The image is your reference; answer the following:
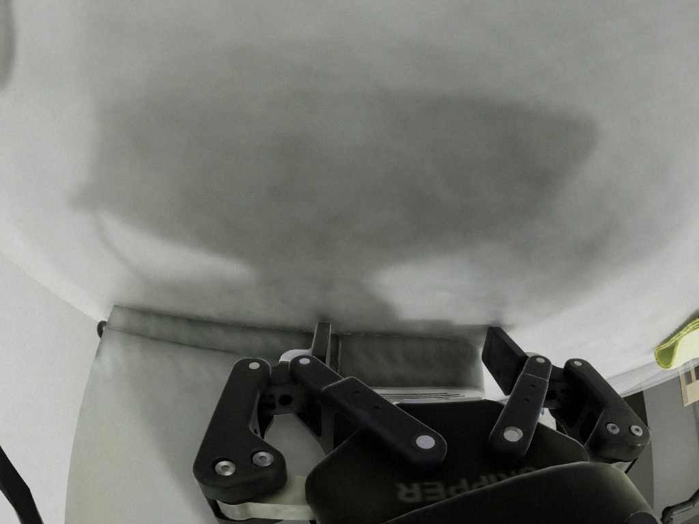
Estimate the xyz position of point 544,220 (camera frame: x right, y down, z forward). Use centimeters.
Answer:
(6.3, -1.4, 8.4)

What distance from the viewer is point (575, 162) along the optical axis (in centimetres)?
6.4

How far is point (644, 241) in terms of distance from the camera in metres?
0.085

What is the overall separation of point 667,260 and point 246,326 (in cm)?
23.6

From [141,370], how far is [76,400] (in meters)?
0.270

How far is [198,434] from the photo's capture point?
128 millimetres

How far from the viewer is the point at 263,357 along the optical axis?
156mm

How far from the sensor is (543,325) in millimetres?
150

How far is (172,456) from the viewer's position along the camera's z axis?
11.8cm

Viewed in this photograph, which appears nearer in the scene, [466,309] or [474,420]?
[474,420]

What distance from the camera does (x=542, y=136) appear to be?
60 mm

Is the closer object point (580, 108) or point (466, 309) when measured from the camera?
point (580, 108)

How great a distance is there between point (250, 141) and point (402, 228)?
0.170 ft

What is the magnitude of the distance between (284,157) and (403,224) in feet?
0.134

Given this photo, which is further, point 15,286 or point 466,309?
point 15,286

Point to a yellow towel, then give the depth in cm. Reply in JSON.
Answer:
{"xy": [668, 355], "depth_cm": 20.4}

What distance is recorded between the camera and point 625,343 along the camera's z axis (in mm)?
188

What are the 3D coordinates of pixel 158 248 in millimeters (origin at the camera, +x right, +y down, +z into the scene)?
(-80, -6, 109)
